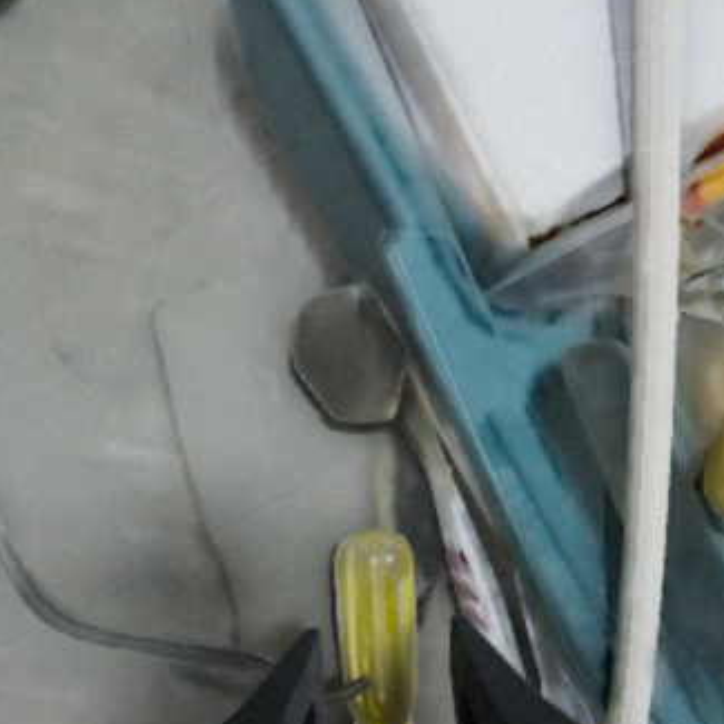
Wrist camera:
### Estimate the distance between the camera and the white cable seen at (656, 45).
From the viewpoint of this photo, the white cable seen at (656, 45) is 10.1 centimeters away.

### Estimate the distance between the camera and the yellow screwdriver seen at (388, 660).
From the viewpoint of this photo, the yellow screwdriver seen at (388, 660) is 10.6 centimeters away.

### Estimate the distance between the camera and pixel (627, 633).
From the viewpoint of this photo, pixel (627, 633) is 8.8 centimeters away.

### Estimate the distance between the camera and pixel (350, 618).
From the viewpoint of this photo, pixel (350, 618) is 11.0 centimeters away.

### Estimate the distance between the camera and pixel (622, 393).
From the viewpoint of this photo, pixel (622, 393) is 11.8 centimeters away.

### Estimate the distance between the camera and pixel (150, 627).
From the viewpoint of this photo, pixel (150, 627) is 11.2 centimeters away.

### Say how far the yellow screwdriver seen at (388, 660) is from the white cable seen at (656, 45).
The yellow screwdriver seen at (388, 660) and the white cable seen at (656, 45) sit about 13.4 centimeters from each other.

